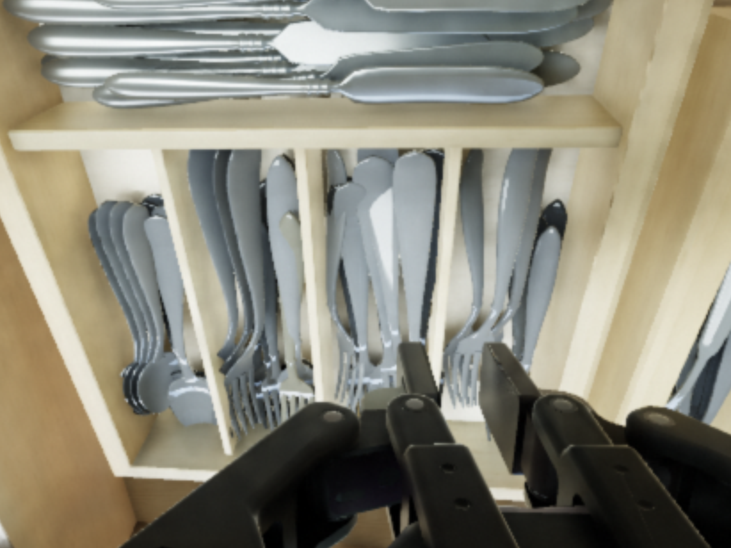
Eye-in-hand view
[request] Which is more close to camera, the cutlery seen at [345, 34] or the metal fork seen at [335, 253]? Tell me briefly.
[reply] Going with the cutlery.
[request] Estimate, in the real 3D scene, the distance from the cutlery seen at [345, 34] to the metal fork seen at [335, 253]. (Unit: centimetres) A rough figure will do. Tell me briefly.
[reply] Approximately 11 centimetres.
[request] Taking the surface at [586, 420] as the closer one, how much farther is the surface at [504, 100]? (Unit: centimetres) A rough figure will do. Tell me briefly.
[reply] By about 12 centimetres.
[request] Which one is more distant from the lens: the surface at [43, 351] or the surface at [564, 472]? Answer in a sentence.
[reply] My answer is the surface at [43, 351].
